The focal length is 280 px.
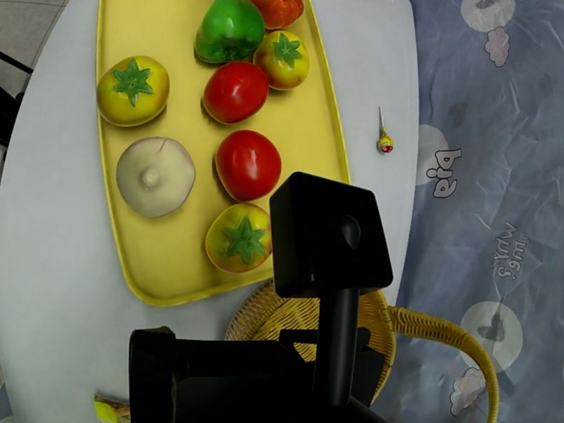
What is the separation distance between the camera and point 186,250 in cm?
29.0

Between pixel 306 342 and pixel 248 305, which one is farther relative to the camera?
pixel 248 305

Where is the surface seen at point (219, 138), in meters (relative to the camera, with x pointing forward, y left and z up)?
(0.302, 0.070, 0.082)

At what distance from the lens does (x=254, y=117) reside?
320mm

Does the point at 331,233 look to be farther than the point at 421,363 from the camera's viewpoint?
No

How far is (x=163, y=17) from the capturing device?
0.256 meters

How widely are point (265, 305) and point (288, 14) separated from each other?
340 mm

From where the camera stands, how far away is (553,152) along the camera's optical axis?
0.822ft

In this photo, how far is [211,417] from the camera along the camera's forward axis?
8.3 cm

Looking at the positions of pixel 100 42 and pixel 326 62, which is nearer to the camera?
pixel 100 42

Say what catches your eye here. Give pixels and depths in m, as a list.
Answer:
- pale round vegetable (146, 191): 0.211 m
- green bell pepper (229, 31): 0.241 m

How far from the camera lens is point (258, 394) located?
0.302 ft

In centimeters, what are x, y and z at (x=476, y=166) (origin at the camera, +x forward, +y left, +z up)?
(37.1, -31.9, 6.8)

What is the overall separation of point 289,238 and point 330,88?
326mm

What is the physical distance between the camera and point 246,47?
26.0 cm

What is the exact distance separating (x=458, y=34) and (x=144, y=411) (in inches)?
27.52

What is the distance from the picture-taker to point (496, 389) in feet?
0.533

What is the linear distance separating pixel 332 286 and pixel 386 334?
0.341 meters
